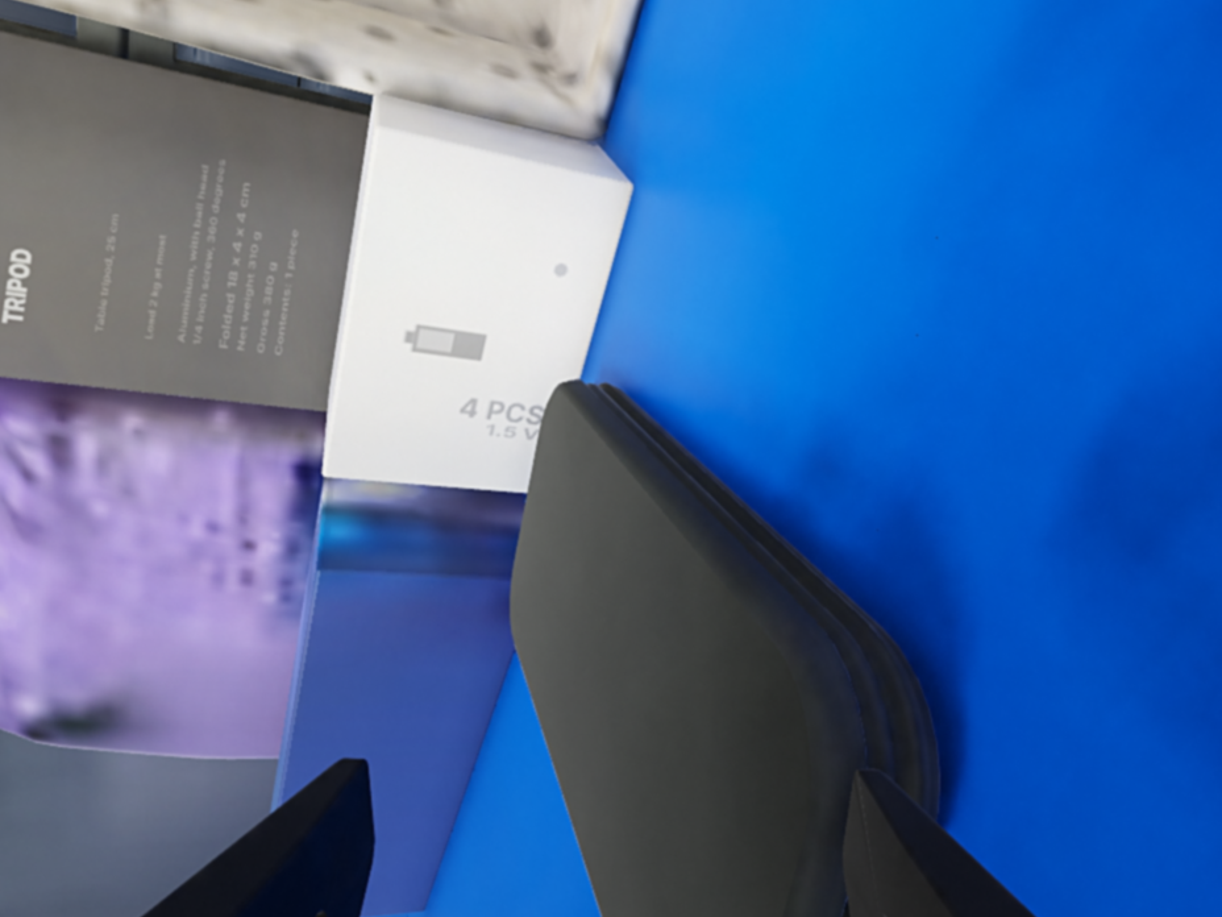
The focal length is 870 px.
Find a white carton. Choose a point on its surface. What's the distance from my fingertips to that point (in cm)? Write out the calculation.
Where the fingertips would meet: at (612, 806), depth ≈ 10.0 cm
White carton: at (439, 254), depth ≈ 30.4 cm
Forward = object depth − fingertip depth = 30.4 − 10.0 = 20.4 cm
Right of the fingertips ≈ -7.3 cm
Down from the fingertips ≈ -9.4 cm
Straight-line distance = √(forward² + right² + down²) = √(20.4² + (-7.3)² + (-9.4)²) = 23.6 cm
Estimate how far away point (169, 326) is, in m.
0.368
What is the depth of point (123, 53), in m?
0.379
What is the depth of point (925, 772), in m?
0.131
